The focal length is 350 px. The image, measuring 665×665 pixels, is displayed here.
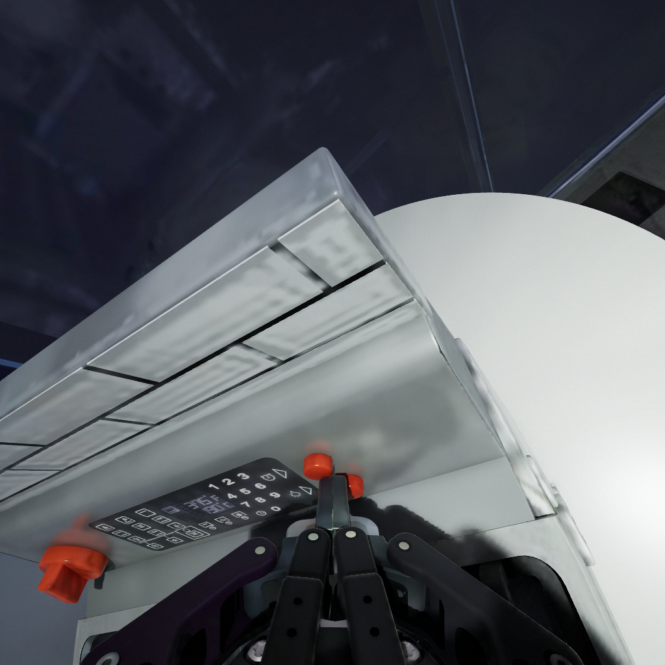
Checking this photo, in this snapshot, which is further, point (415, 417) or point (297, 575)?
point (415, 417)

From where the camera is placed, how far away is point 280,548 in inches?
5.07

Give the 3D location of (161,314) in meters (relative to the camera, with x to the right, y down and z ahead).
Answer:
(-0.050, -0.005, 0.102)

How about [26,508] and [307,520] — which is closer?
[307,520]

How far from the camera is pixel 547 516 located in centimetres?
16.1

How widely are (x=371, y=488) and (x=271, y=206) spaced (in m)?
0.164

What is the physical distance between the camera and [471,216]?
64.2 cm

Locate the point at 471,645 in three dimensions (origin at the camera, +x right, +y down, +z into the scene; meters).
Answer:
(0.043, 0.097, 0.109)

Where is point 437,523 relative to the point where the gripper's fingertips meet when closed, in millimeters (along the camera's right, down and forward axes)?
(55, 18, 7)

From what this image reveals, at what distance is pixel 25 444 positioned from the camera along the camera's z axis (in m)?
0.158

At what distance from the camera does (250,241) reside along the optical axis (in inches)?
3.51

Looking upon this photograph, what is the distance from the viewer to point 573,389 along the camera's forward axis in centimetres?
47.8

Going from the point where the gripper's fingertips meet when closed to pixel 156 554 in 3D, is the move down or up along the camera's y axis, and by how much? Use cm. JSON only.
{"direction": "down", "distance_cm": 8.7}

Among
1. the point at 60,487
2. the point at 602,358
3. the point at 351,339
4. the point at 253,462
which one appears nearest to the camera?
the point at 351,339

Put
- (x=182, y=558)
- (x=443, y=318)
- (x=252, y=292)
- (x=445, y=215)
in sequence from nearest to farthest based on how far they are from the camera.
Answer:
(x=252, y=292), (x=182, y=558), (x=443, y=318), (x=445, y=215)

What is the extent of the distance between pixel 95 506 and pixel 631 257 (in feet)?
2.186

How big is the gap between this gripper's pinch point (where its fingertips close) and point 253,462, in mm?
43

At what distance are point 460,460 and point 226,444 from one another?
0.382 ft

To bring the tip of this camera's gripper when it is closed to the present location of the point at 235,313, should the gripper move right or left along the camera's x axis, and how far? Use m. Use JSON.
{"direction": "left", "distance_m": 0.030}

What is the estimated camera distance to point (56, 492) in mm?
224

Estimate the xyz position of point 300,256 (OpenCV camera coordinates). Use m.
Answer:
(-0.009, -0.020, 0.093)

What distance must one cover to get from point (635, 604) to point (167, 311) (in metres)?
0.564

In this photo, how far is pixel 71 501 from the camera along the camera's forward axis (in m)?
0.214

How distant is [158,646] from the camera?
8.9 cm

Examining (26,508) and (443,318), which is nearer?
(26,508)

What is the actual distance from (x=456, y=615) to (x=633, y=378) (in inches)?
19.36

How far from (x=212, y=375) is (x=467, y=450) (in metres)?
0.125
